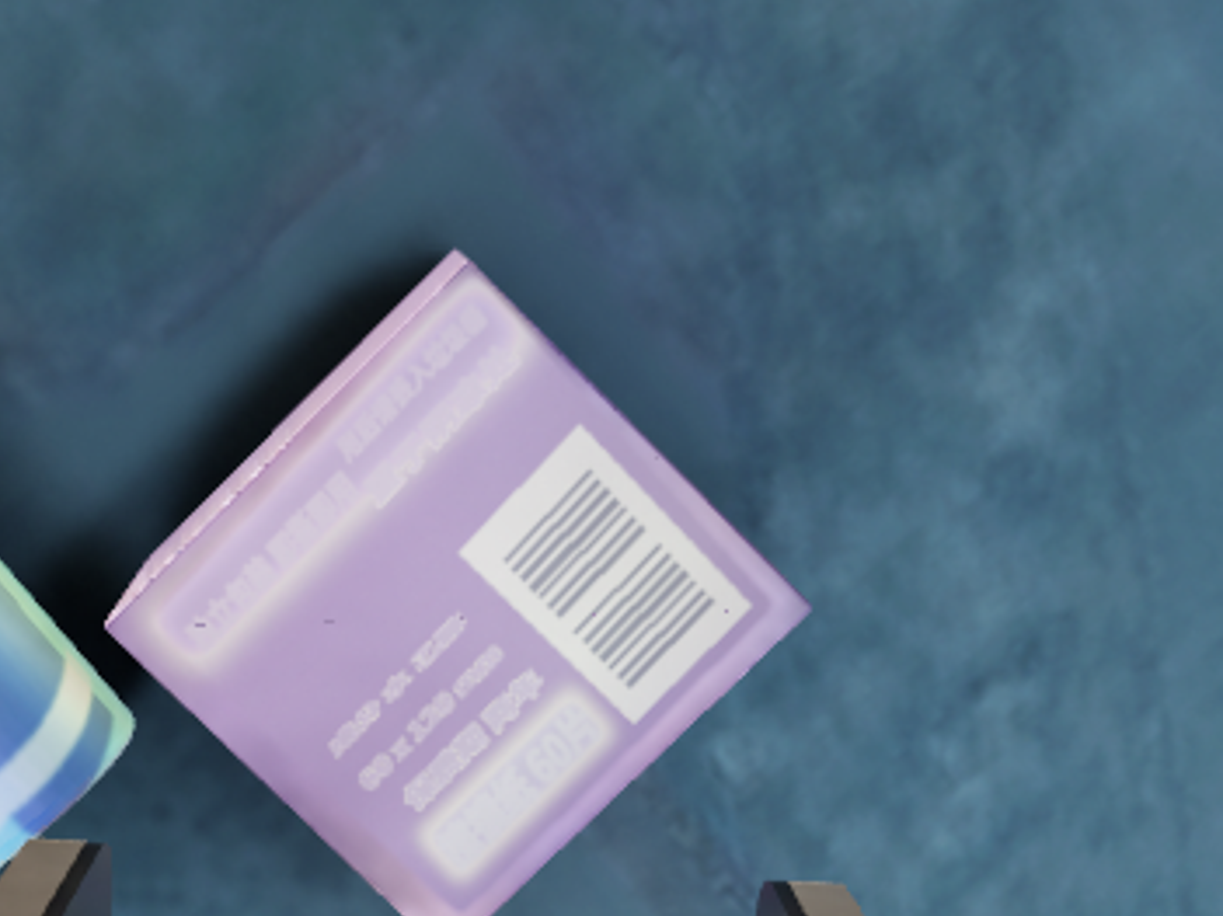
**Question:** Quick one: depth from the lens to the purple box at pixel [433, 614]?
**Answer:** Close to 228 mm.

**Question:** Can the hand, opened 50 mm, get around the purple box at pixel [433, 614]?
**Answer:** no

